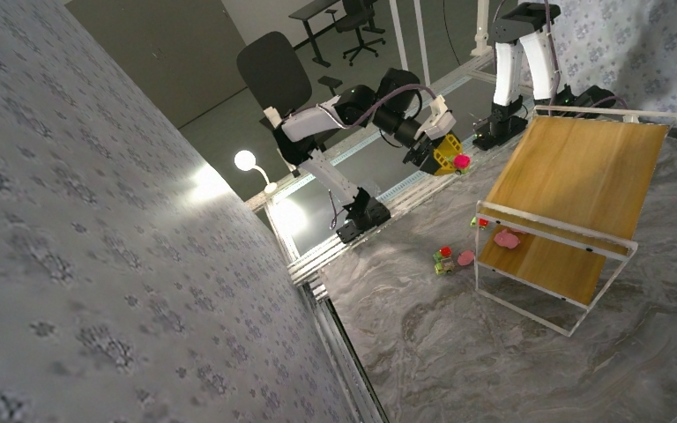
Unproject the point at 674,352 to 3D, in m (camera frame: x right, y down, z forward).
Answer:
(0.652, 0.273, 0.545)

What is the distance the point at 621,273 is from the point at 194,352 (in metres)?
0.890

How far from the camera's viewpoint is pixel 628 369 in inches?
21.72

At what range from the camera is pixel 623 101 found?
2.155 ft

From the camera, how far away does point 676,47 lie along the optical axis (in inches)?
29.39

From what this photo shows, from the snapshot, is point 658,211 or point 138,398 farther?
point 658,211

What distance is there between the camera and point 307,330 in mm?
791

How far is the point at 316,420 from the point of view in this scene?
0.505 meters

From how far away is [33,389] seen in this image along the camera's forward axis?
17.5 cm

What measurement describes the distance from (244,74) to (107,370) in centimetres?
222.1

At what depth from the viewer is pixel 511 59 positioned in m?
0.804

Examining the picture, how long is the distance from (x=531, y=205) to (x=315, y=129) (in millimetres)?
480

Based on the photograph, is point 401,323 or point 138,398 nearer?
point 138,398

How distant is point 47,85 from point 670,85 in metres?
1.410

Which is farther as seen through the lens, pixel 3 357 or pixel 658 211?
pixel 658 211

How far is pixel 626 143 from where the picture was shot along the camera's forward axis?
1.607ft

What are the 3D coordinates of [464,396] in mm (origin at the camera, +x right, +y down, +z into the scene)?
(277, 404, 615)
